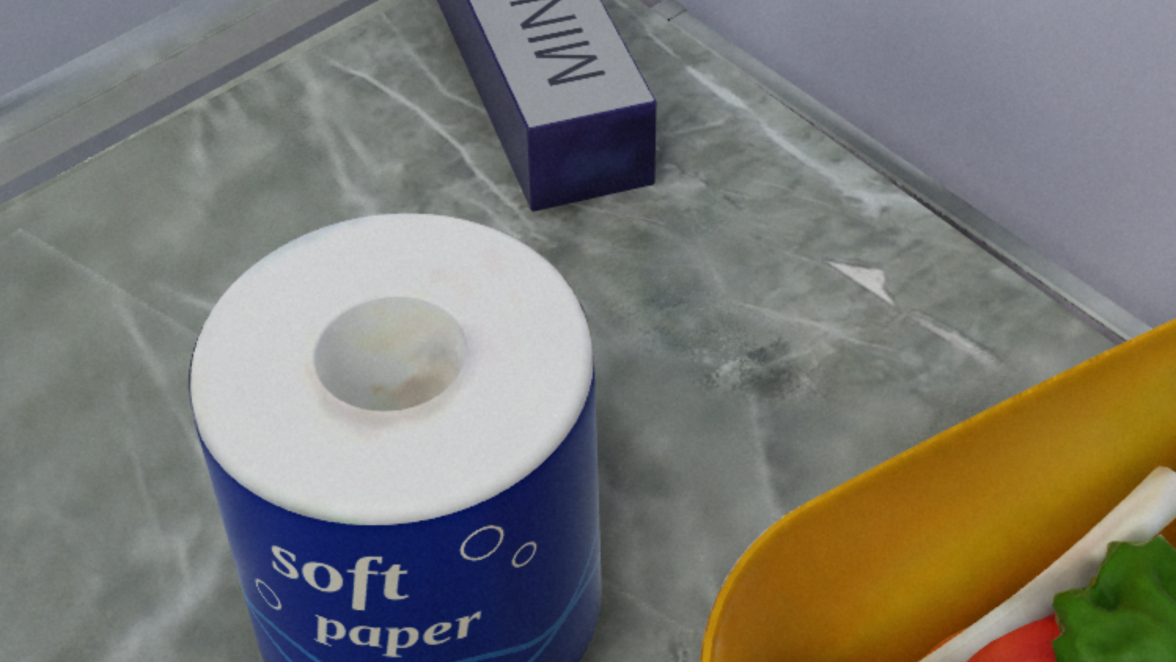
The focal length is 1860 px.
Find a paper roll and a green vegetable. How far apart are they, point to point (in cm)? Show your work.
Paper roll: pixel (452, 535), depth ≈ 45.6 cm
Green vegetable: pixel (1128, 645), depth ≈ 45.2 cm
Gap in the image plane ≈ 16.6 cm
Depth gap = 45.6 - 45.2 = 0.4 cm
Total distance = √(gap in the image plane² + depth gap²) = √(16.6² + 0.4²) = 16.6 cm
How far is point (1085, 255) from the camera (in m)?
0.69
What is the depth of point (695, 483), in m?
0.59
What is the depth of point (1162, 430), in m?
0.51
